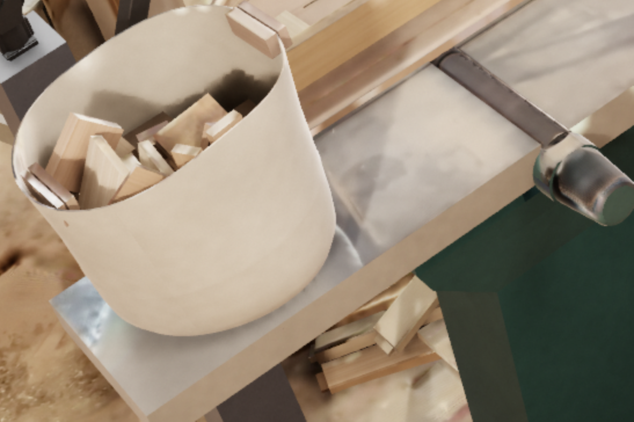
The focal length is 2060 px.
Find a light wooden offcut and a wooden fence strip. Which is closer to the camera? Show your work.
Light wooden offcut: pixel (423, 299), depth ≈ 397.8 cm
Wooden fence strip: pixel (337, 30), depth ≈ 335.4 cm
Depths: 335.4 < 397.8
Answer: wooden fence strip
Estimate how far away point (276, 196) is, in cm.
288.7
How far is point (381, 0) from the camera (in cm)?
337.1
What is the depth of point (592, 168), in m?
3.070
